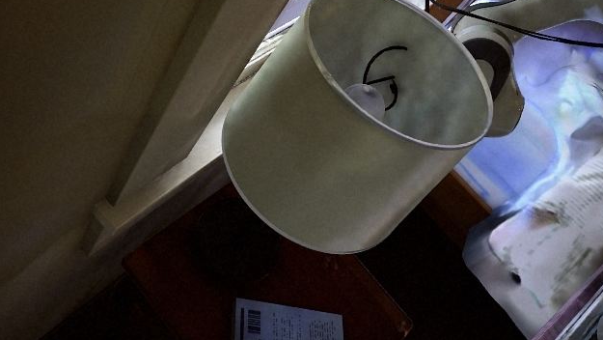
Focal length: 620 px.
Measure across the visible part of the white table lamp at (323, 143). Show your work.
True size ≈ 52.9 cm
Edges: (203, 268), (441, 23)
Size in pixels = √((441 - 203)² + (268 - 23)²) = 342 px
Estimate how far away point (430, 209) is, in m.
1.449
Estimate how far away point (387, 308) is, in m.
1.136
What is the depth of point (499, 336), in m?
1.866
